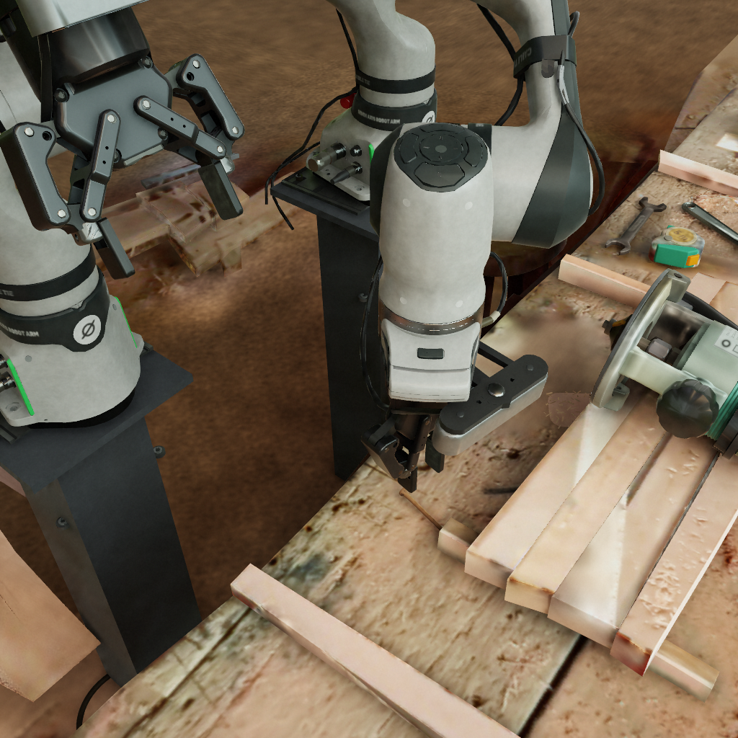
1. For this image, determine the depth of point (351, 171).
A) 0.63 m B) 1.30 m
B
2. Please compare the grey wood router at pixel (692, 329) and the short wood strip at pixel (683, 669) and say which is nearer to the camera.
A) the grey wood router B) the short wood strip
B
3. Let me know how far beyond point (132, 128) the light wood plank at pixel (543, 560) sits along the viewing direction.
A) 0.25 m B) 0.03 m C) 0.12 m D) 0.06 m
A
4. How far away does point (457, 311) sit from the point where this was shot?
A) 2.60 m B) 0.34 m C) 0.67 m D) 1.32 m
C
